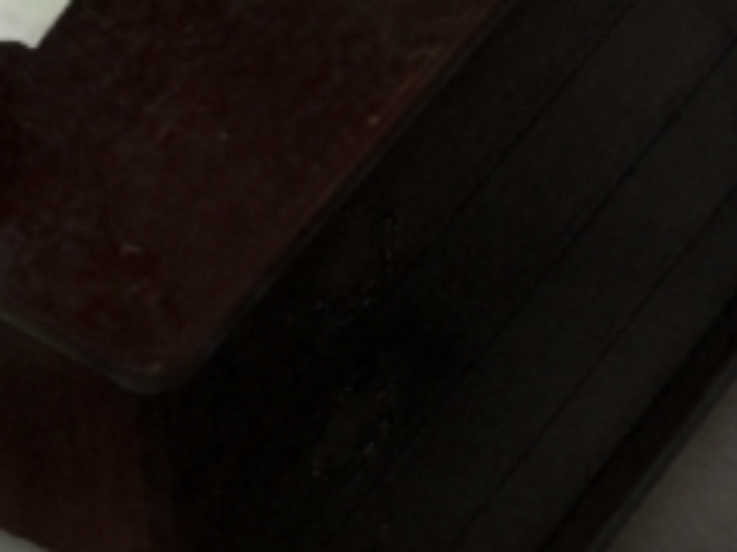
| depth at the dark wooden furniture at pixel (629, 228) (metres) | 2.0 |
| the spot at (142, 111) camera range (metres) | 1.6 |
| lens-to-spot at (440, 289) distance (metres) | 1.8 |
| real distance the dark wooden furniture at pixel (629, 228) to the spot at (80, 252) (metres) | 0.6 |
